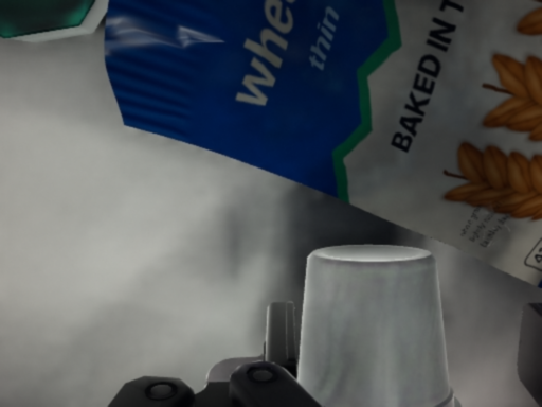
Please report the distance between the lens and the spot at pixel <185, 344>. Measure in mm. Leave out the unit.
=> 193
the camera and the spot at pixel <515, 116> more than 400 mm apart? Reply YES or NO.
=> NO
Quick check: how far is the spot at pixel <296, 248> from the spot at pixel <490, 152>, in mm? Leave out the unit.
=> 65
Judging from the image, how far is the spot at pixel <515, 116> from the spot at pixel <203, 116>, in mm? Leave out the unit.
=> 86
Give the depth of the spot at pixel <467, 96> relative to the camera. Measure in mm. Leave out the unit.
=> 161
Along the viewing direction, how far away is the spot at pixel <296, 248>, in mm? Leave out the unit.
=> 193
